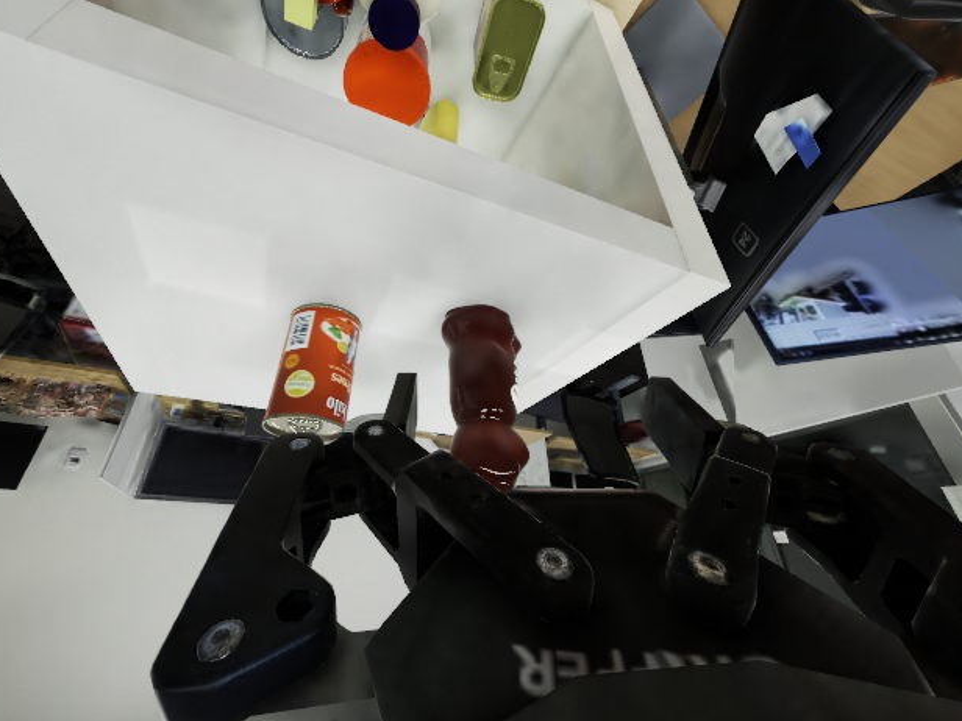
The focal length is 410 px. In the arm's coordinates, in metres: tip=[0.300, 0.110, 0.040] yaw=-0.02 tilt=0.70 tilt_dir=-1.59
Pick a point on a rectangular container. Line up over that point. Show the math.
Rectangular container: pixel (511, 7)
Spot straight below the gripper: (510, 213)
Offset right in the picture ≈ 0.021 m
Offset up in the picture ≈ -0.018 m, ignoring height (the point only appears above the landing spot because of the viewpoint)
Picture right, in the arm's axes = (cos(yaw), sin(yaw)) = (cos(-0.02), sin(-0.02)) = (1.000, -0.020)
Picture up, in the arm's axes = (-sin(yaw), cos(yaw)) = (0.020, 1.000)
Move = offset right * picture right + offset up * picture up = 0.021 * (1.000, -0.020) + (-0.018) * (0.020, 1.000) = (0.021, -0.018) m
Target = tip + move = (0.300, 0.110) + (0.021, -0.018) = (0.321, 0.092) m
Length of the move = sqrt(0.021^2 + (-0.018)^2) = 0.028 m
Lined up before moving (within 0.02 m)? 0.028 >= 0.02, so no
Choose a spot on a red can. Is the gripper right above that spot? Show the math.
Red can: pixel (295, 394)
Spot straight below the gripper: (510, 213)
Offset right in the picture ≈ -0.127 m
Offset up in the picture ≈ -0.090 m
Picture right, in the arm's axes = (cos(yaw), sin(yaw)) = (cos(-0.02), sin(-0.02)) = (1.000, -0.020)
Picture up, in the arm's axes = (-sin(yaw), cos(yaw)) = (0.020, 1.000)
Move = offset right * picture right + offset up * picture up = -0.127 * (1.000, -0.020) + (-0.090) * (0.020, 1.000) = (-0.129, -0.087) m
Target = tip + move = (0.300, 0.110) + (-0.129, -0.087) = (0.171, 0.023) m
Length of the move = sqrt((-0.129)^2 + (-0.087)^2) = 0.156 m
Lined up (within 0.02 m)? 0.156 >= 0.02, so no
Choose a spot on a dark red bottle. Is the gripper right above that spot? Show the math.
Dark red bottle: pixel (491, 353)
Spot straight below the gripper: (510, 213)
Offset right in the picture ≈ -0.003 m
Offset up in the picture ≈ -0.083 m
Picture right, in the arm's axes = (cos(yaw), sin(yaw)) = (cos(-0.02), sin(-0.02)) = (1.000, -0.020)
Picture up, in the arm's axes = (-sin(yaw), cos(yaw)) = (0.020, 1.000)
Move = offset right * picture right + offset up * picture up = -0.003 * (1.000, -0.020) + (-0.083) * (0.020, 1.000) = (-0.005, -0.083) m
Target = tip + move = (0.300, 0.110) + (-0.005, -0.083) = (0.295, 0.027) m
Length of the move = sqrt((-0.005)^2 + (-0.083)^2) = 0.083 m
Lined up (within 0.02 m)? 0.083 >= 0.02, so no
